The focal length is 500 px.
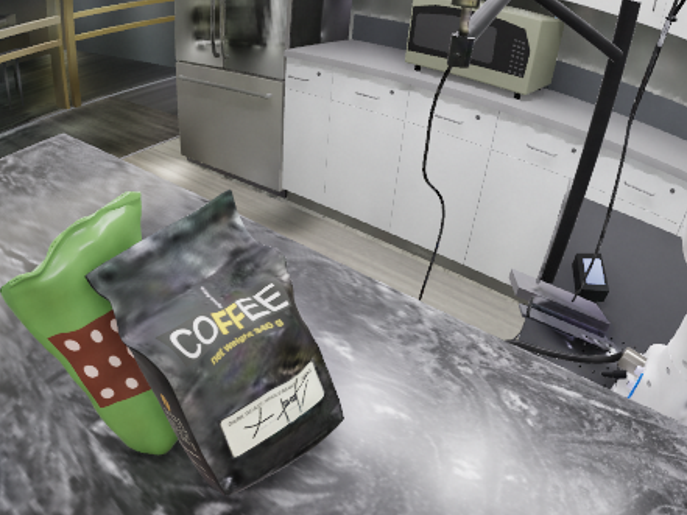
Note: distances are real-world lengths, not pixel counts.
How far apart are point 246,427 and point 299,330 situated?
0.269ft

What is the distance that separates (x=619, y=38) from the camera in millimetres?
645

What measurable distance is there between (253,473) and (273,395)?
0.209ft

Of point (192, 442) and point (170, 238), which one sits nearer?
point (192, 442)

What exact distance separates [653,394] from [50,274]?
28.32 inches

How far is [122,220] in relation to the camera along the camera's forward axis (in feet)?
1.121

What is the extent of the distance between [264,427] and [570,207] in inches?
29.88

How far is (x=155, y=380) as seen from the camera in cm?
32.2

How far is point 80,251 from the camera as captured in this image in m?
0.312

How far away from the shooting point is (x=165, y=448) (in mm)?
384

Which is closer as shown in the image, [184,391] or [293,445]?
[184,391]

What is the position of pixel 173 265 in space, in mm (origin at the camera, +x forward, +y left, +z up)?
(359, 127, -5)

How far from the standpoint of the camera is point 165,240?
0.360 m

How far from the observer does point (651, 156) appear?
1.622 metres

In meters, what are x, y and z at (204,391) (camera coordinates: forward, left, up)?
(0.320, 0.095, -0.089)

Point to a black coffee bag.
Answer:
(217, 282)

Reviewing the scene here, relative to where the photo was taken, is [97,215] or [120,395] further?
[120,395]

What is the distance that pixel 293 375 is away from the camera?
0.362 metres
